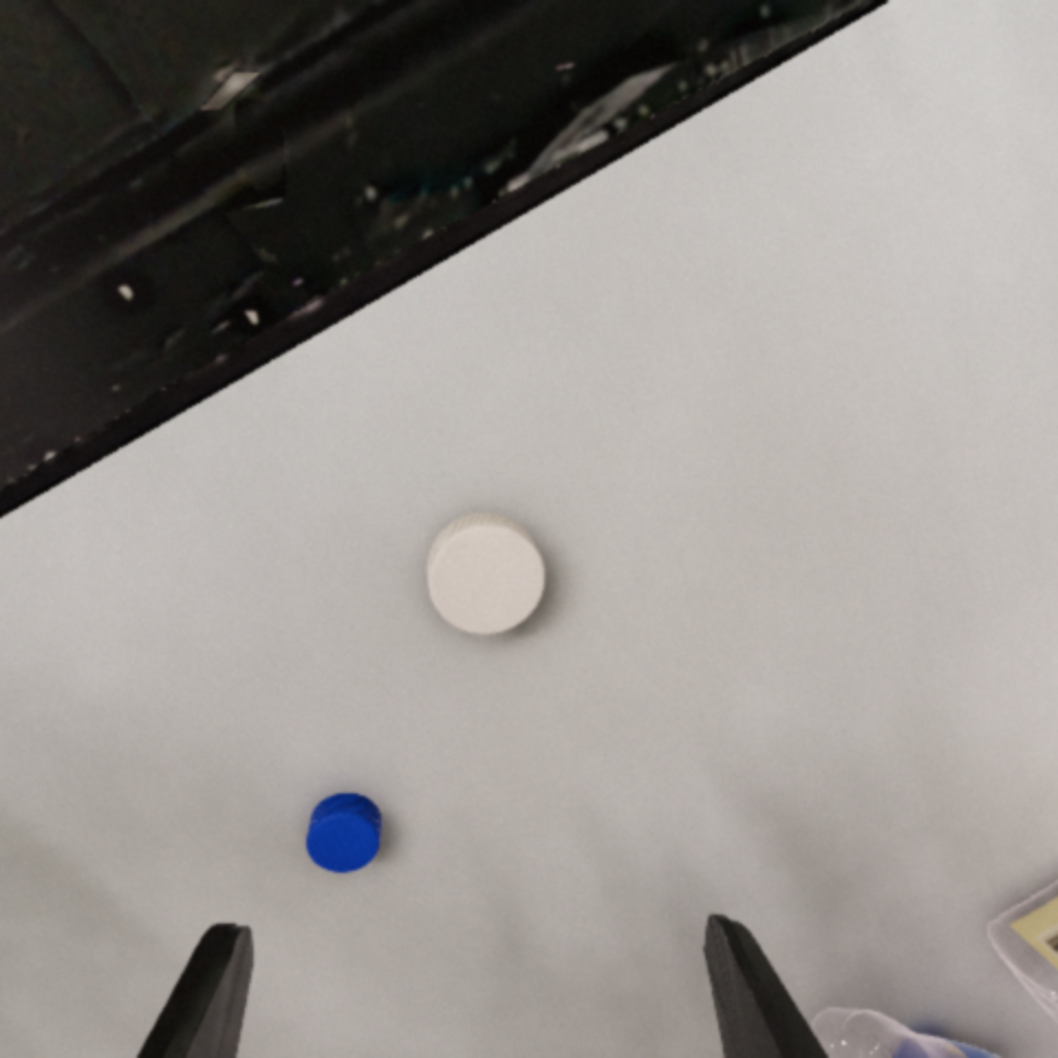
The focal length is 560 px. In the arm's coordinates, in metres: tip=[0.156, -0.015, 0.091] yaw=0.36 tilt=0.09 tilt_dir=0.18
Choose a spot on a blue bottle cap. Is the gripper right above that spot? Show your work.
Blue bottle cap: at (340, 829)
Where the gripper would land: (444, 632)
Error right in the image ≈ -0.044 m
Error up in the image ≈ -0.080 m
Image right, in the arm's axes = (cos(yaw), sin(yaw)) = (cos(0.36), sin(0.36)) = (0.936, 0.352)
Image up, in the arm's axes = (-sin(yaw), cos(yaw)) = (-0.352, 0.936)
Move = error right × image right + error up × image up = -0.044 × (0.936, 0.352) + (-0.080) × (-0.352, 0.936) = (-0.013, -0.090) m
Goal = tip + move = (0.156, -0.015) + (-0.013, -0.090) = (0.143, -0.105) m
Distance to move = √((-0.013)² + (-0.090)²) = 0.091 m
Lined up (within 0.02 m)? 0.091 ≥ 0.02, so no
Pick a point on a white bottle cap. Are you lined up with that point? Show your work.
White bottle cap: at (470, 578)
Where the gripper would land: (444, 632)
Error right in the image ≈ 0.009 m
Error up in the image ≈ 0.029 m
Image right, in the arm's axes = (cos(yaw), sin(yaw)) = (cos(0.36), sin(0.36)) = (0.936, 0.352)
Image up, in the arm's axes = (-sin(yaw), cos(yaw)) = (-0.352, 0.936)
Move = error right × image right + error up × image up = 0.009 × (0.936, 0.352) + 0.029 × (-0.352, 0.936) = (-0.002, 0.030) m
Goal = tip + move = (0.156, -0.015) + (-0.002, 0.030) = (0.154, 0.015) m
Distance to move = √((-0.002)² + 0.030²) = 0.030 m
Lined up (within 0.02 m)? 0.030 ≥ 0.02, so no
